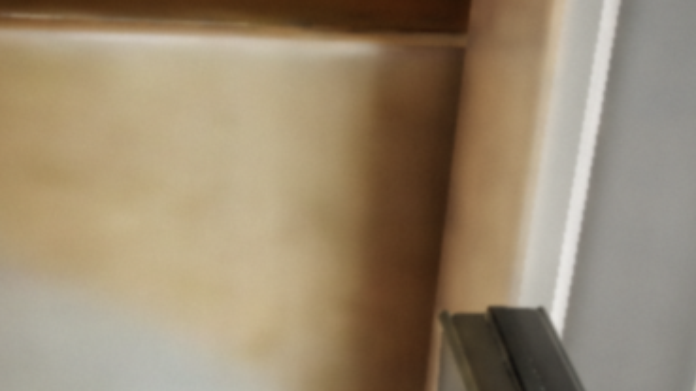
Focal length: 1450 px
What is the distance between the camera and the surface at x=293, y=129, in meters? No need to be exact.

0.26 m.

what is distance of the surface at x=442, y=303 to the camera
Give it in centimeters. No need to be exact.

I'd estimate 27 cm.

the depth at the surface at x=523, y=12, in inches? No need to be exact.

Estimated at 8 in.

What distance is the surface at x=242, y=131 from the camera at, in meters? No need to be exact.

Maybe 0.26 m.

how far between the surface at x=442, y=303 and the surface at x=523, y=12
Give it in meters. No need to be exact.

roughly 0.08 m

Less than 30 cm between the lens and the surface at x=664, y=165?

Yes

